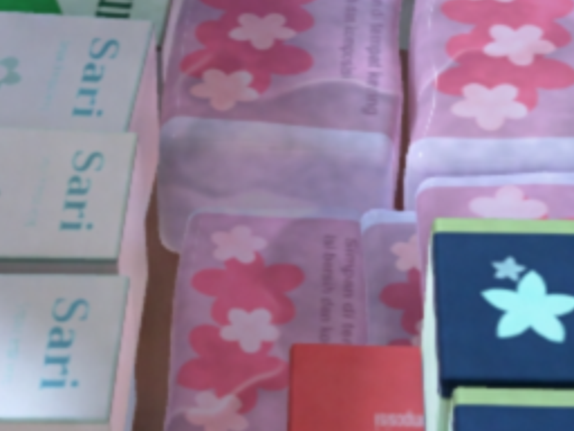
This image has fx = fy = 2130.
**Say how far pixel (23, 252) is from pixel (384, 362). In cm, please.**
13.3

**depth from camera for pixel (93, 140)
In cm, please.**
57.3

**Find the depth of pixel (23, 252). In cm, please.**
54.3

